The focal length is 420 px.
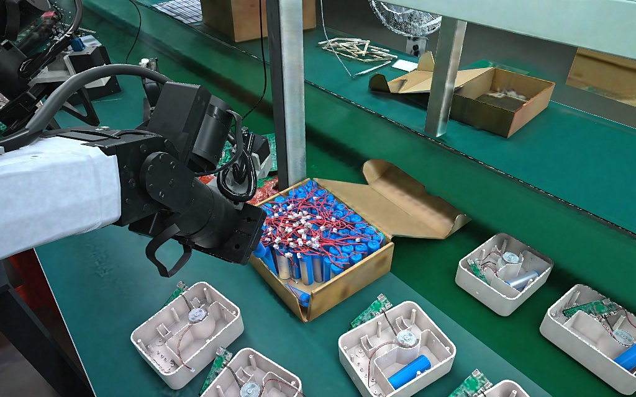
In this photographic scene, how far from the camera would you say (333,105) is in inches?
47.48

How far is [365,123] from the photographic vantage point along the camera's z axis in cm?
111.7

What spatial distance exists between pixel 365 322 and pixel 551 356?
25.8 centimetres

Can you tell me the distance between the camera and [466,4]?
414mm

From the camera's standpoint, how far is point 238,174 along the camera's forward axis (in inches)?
17.71

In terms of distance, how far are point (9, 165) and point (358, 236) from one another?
0.491 metres

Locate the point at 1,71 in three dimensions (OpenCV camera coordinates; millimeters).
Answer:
(-399, -160, 532)

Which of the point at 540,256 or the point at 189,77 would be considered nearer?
the point at 540,256

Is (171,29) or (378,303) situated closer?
(378,303)

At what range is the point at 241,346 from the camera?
1.945ft

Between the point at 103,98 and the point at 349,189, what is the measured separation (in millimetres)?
874

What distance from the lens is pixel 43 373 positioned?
35.97 inches

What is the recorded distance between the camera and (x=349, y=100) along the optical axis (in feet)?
3.952

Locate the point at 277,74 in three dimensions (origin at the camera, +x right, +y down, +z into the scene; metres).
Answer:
(-0.062, -0.190, 0.649)

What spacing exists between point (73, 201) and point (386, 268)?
503mm

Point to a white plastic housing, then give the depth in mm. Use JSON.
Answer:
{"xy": [391, 337], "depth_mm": 581}

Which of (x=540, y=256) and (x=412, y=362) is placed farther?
(x=540, y=256)

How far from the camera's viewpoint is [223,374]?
1.697ft
